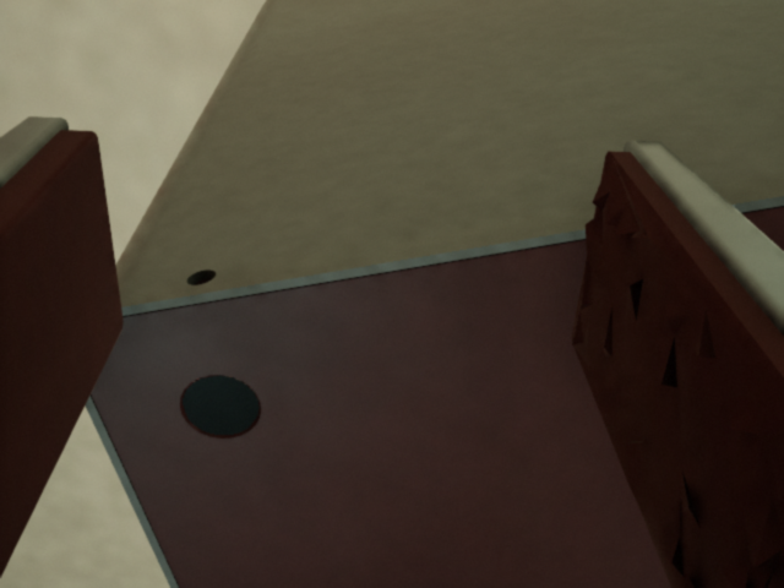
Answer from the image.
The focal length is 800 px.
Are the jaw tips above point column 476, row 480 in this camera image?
Yes.
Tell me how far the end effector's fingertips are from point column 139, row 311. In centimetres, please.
5.1 cm from the fingertips.
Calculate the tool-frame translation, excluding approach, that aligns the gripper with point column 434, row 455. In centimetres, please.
In the gripper frame, pointing the fingers straight at point column 434, row 455 calls for a shift of 1.2 cm to the right and 5.5 cm down.
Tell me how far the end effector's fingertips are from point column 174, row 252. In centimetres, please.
6.0 cm from the fingertips.
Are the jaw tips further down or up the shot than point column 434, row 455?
The jaw tips are further up in the shot.
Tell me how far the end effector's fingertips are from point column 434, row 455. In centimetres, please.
6.4 cm from the fingertips.
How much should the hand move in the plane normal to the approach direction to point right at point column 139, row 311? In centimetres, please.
Move 3.2 cm to the left and 2.6 cm down.
